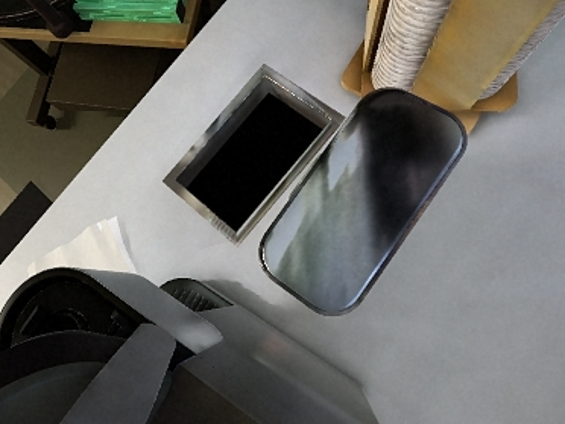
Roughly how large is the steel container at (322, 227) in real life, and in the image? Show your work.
True span ≈ 23.2 cm
Opposite edges: (293, 295), (428, 100)
Span in the image = √((428 - 293)² + (295 - 100)²) = 237 px
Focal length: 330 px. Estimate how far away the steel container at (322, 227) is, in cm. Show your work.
Depth = focal length × true span / span in the image = 330 × 23.2 / 237 = 32.3 cm
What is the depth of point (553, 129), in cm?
50.2
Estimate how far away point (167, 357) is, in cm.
20.6
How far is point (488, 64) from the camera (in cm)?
40.7
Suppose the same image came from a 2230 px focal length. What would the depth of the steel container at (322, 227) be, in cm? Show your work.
Depth = focal length × true span / span in the image = 2230 × 23.2 / 237 = 218.3 cm
